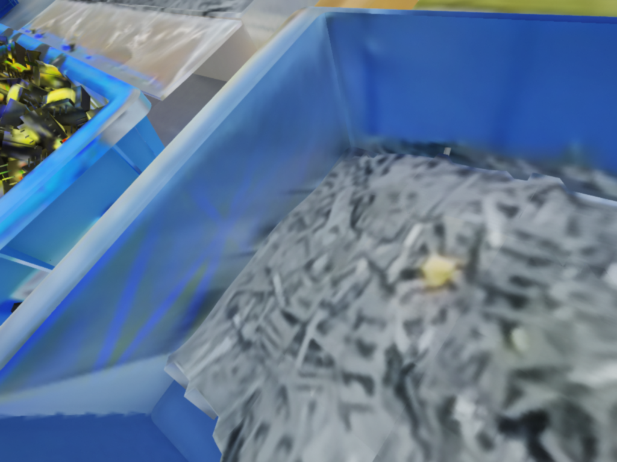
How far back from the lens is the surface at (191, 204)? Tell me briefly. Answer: About 16.5 centimetres.
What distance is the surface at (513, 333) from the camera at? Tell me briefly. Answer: Somewhere near 11.5 centimetres.
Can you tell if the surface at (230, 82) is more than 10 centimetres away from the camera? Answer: yes
